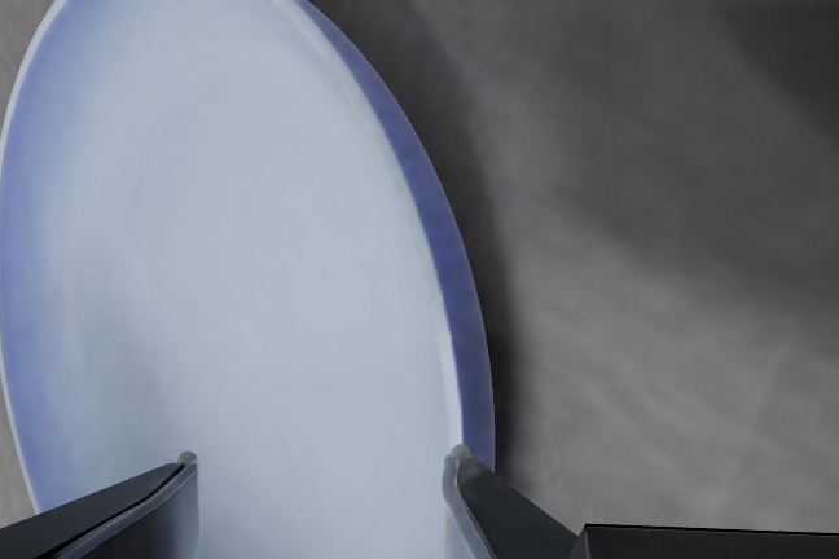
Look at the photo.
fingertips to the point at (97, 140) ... 19.6 cm
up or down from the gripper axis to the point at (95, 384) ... down
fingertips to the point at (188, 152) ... 16.0 cm
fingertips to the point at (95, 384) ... 20.9 cm
